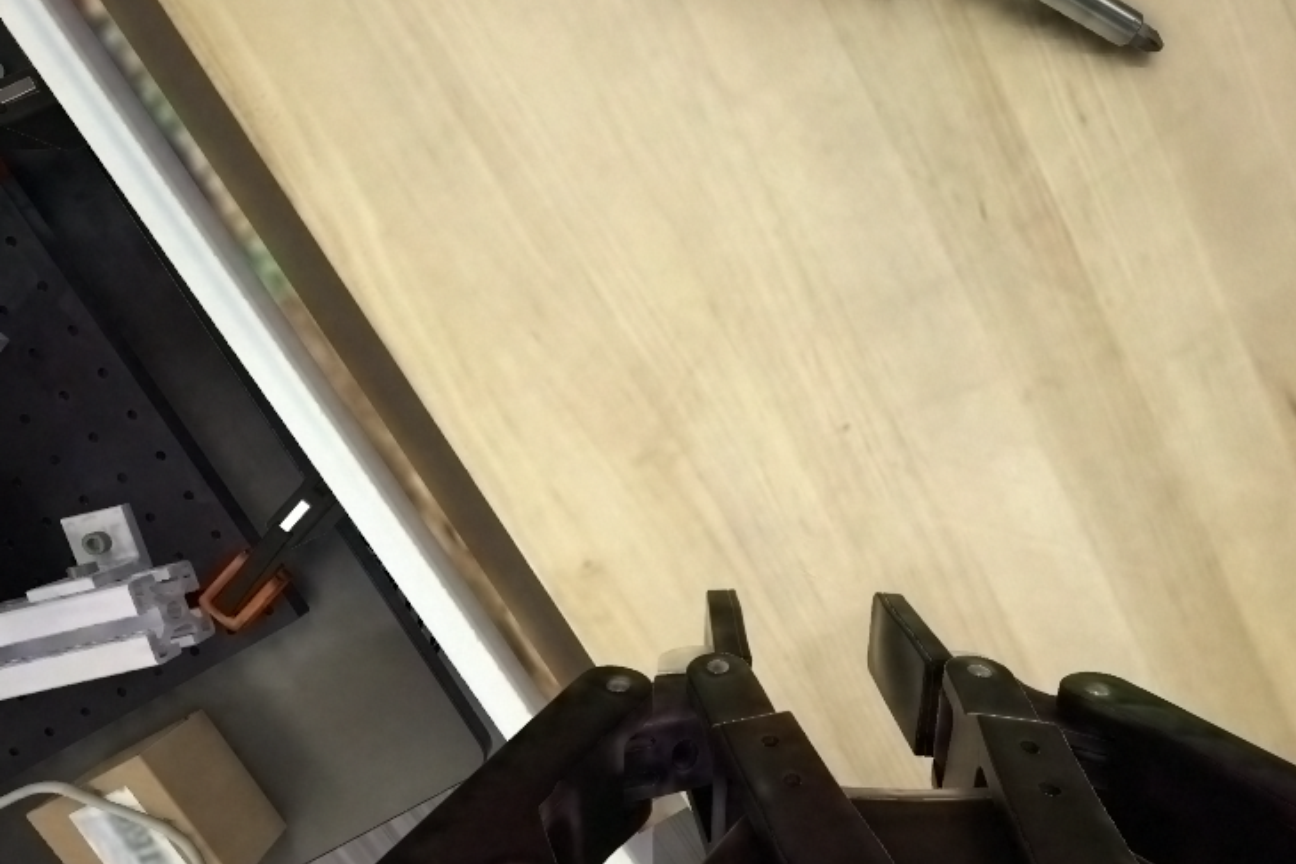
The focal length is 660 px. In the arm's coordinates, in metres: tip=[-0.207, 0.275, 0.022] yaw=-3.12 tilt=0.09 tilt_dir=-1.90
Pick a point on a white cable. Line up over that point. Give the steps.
White cable: pixel (16, 795)
Spot straight below the gripper: (752, 542)
Offset right in the picture: about -0.374 m
Offset up in the picture: about -0.160 m
Picture right, in the arm's axes = (cos(yaw), sin(yaw)) = (cos(-3.12), sin(-3.12)) = (-1.000, -0.022)
Picture up, in the arm's axes = (-sin(yaw), cos(yaw)) = (0.022, -1.000)
Move = offset right * picture right + offset up * picture up = -0.374 * (-1.000, -0.022) + (-0.160) * (0.022, -1.000) = (0.370, 0.168) m
New position = tip + move = (-0.207, 0.275) + (0.370, 0.168) = (0.163, 0.443) m
Length of the move = sqrt(0.370^2 + 0.168^2) = 0.406 m
Lined up before moving (within 0.02 m)? 0.406 >= 0.02, so no
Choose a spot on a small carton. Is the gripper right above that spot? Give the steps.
Small carton: pixel (203, 792)
Spot straight below the gripper: (752, 542)
Offset right in the picture: about -0.292 m
Offset up in the picture: about -0.172 m
Picture right, in the arm's axes = (cos(yaw), sin(yaw)) = (cos(-3.12), sin(-3.12)) = (-1.000, -0.022)
Picture up, in the arm's axes = (-sin(yaw), cos(yaw)) = (0.022, -1.000)
Move = offset right * picture right + offset up * picture up = -0.292 * (-1.000, -0.022) + (-0.172) * (0.022, -1.000) = (0.288, 0.178) m
New position = tip + move = (-0.207, 0.275) + (0.288, 0.178) = (0.081, 0.453) m
Length of the move = sqrt(0.288^2 + 0.178^2) = 0.339 m
Lined up (within 0.02 m)? 0.339 >= 0.02, so no
